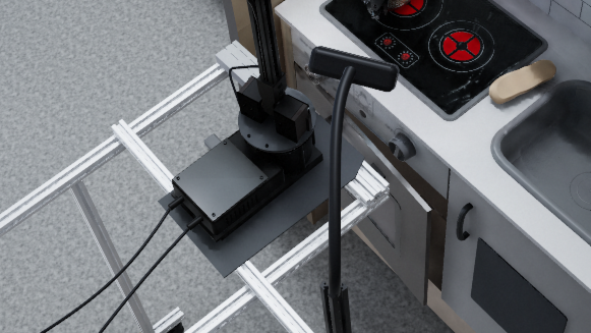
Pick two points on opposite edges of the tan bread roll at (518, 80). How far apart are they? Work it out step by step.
True size ≈ 9.8 cm
Opposite edges: (489, 95), (554, 64)
Apparent size = √((554 - 489)² + (95 - 64)²) = 72 px
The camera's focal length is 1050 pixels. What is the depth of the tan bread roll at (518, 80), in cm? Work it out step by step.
Depth = focal length · true size / apparent size = 1050 · 9.8 / 72 = 142.9 cm
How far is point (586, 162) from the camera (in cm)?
142.9
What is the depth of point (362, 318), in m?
2.000
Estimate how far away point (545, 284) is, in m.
1.376
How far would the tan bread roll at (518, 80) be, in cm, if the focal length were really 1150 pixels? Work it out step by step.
Depth = focal length · true size / apparent size = 1150 · 9.8 / 72 = 156.5 cm
